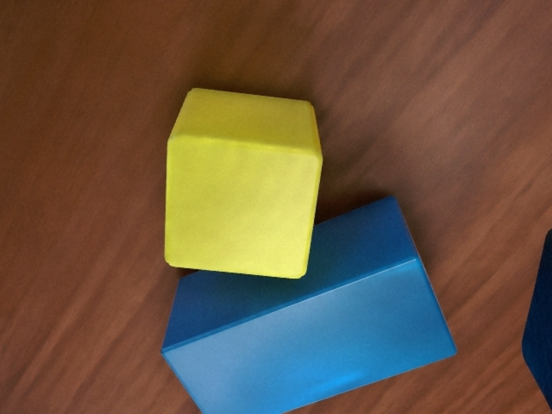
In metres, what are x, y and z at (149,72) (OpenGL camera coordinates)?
(-0.028, 0.030, -0.136)

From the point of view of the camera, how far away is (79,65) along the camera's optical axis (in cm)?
13.5

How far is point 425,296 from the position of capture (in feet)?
0.419

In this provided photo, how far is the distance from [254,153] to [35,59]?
0.191 feet

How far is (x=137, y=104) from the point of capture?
0.139 meters

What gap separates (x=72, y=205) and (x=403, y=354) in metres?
0.086

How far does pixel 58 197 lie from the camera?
0.150 metres

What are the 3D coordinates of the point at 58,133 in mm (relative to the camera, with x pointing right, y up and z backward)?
(-50, 17, -142)

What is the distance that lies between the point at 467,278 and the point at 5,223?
0.119 m

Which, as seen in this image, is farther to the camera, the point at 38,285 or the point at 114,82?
the point at 38,285

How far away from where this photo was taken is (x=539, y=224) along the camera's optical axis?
0.153 m

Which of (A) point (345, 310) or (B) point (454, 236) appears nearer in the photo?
(A) point (345, 310)

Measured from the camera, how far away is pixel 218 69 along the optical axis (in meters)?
0.135

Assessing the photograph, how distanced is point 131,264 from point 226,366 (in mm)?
40

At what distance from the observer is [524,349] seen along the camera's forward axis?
86 millimetres

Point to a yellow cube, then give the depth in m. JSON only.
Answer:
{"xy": [247, 199], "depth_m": 0.116}

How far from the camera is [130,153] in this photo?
0.145 m

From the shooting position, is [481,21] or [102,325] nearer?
[481,21]
